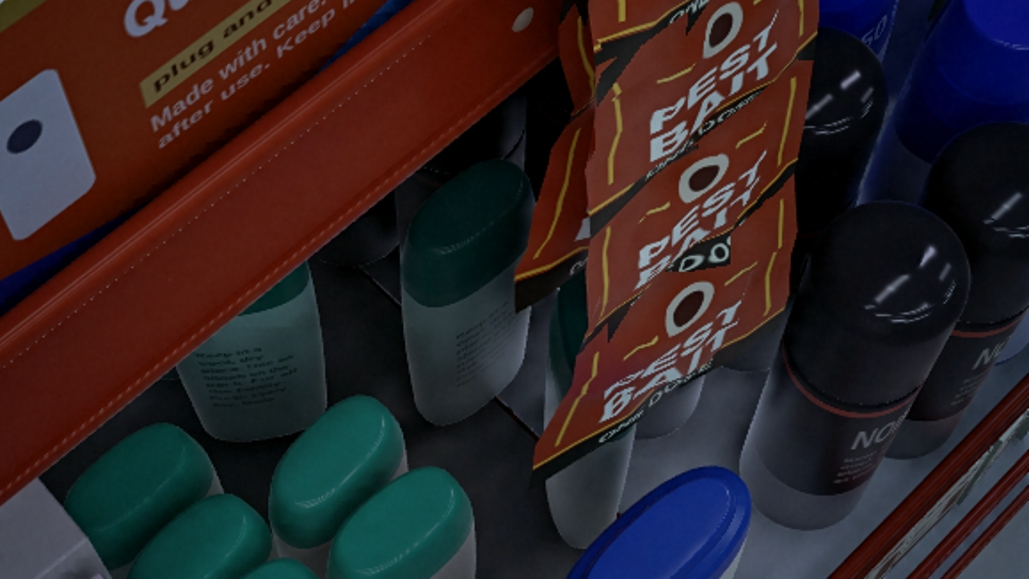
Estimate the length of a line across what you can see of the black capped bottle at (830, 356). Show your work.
Actual size ~ 4.5 cm
Endpoints: (783, 333), (914, 398)
Size in the image = sqrt((914 - 783)**2 + (398 - 333)**2) = 146 px
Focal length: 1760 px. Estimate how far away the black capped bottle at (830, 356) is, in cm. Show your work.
Depth = focal length * actual size / size in the image = 1760 * 4.5 / 146 = 54.2 cm
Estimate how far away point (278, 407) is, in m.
0.64
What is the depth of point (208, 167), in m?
0.32
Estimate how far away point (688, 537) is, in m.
0.49
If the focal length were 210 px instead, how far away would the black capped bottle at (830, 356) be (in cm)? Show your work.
Depth = focal length * actual size / size in the image = 210 * 4.5 / 146 = 6.5 cm
